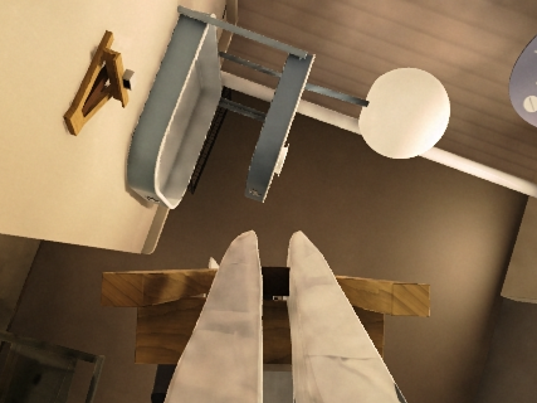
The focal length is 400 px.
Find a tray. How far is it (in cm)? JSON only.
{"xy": [179, 142], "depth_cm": 102.7}
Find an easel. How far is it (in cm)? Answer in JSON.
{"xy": [81, 102], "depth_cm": 48.7}
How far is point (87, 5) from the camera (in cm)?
44.9
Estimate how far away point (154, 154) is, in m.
0.710
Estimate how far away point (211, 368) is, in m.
0.076
